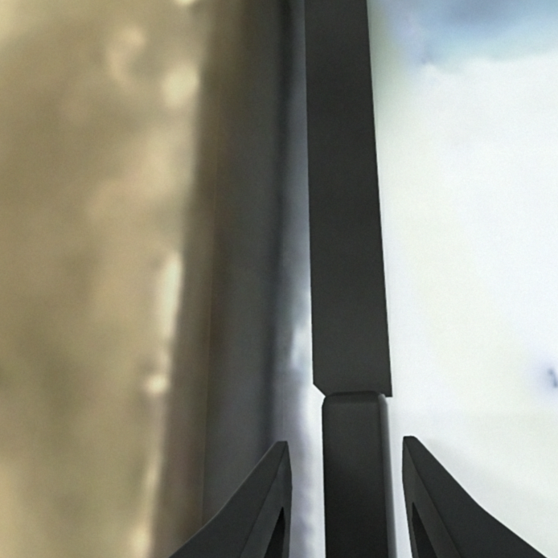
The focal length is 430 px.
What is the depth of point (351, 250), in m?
0.137
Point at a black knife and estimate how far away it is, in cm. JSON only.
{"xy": [334, 198], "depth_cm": 14.3}
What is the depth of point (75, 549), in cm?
10.1
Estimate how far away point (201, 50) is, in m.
0.125
